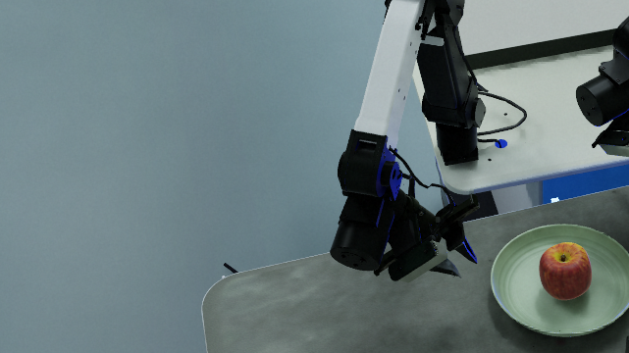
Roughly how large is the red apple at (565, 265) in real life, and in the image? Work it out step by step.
Physical span ≈ 7.7 cm
Edge pixels: (565, 242), (565, 300)
Apparent span = 300 - 242 = 58 px
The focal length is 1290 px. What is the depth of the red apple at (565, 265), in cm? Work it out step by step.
Depth = focal length × physical span / apparent span = 1290 × 7.7 / 58 = 171.3 cm
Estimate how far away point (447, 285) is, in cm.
177.5
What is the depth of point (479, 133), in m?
1.94
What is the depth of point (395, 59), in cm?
152.5
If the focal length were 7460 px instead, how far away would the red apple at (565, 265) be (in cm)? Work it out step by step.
Depth = focal length × physical span / apparent span = 7460 × 7.7 / 58 = 990.4 cm
